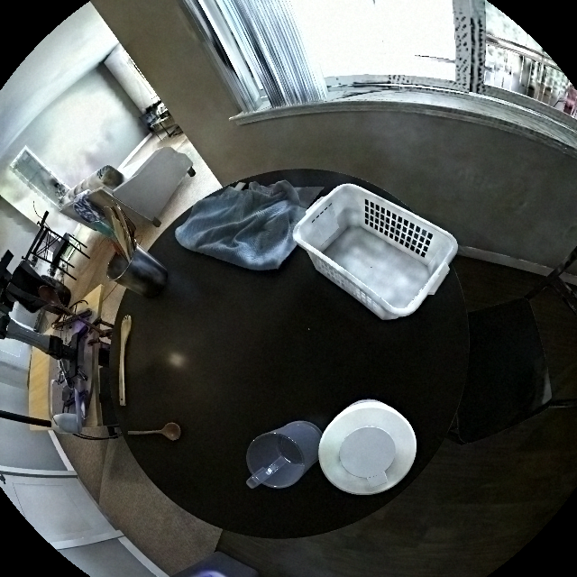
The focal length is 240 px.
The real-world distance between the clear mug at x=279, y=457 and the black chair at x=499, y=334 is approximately 30 inches.
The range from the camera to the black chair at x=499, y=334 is 23 inches.
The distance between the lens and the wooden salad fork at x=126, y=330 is 26 inches.
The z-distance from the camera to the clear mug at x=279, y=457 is 15 inches.
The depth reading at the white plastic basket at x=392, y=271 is 19 inches.
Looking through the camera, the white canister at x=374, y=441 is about 8 inches away.
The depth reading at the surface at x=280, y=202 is 26 inches.
